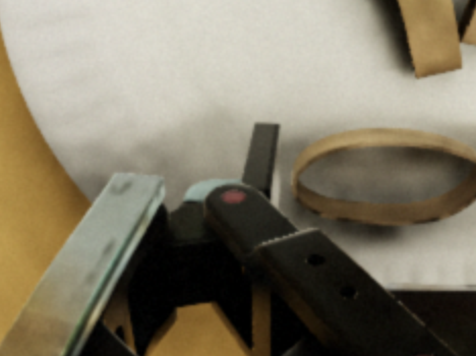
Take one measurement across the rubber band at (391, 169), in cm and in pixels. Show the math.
Real size ≈ 2.7 cm
Edge pixels: (391, 128), (391, 225)
Size in pixels = 225 - 128 = 97 px
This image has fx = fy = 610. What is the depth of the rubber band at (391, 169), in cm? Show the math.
Depth = focal length · real size / size in pixels = 610 · 2.7 / 97 = 17.0 cm
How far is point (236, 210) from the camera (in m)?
0.113
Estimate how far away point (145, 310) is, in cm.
11.5
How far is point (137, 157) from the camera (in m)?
0.167
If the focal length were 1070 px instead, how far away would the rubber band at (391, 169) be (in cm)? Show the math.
Depth = focal length · real size / size in pixels = 1070 · 2.7 / 97 = 29.8 cm
